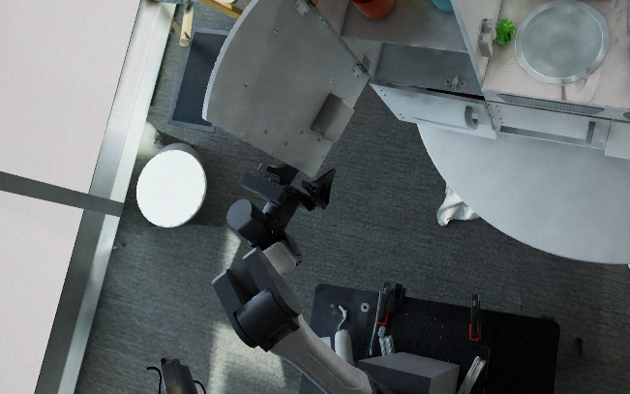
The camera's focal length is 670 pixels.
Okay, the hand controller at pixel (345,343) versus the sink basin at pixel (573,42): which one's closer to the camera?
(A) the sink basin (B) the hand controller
A

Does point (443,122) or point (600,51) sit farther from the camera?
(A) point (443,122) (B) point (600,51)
A

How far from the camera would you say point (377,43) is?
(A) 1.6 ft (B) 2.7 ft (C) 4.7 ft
C

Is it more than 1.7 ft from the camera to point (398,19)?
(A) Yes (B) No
A

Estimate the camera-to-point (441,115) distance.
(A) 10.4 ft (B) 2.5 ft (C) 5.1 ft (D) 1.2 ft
C

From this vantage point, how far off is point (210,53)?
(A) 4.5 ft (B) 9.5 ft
B

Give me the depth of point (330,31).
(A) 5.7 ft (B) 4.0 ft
B

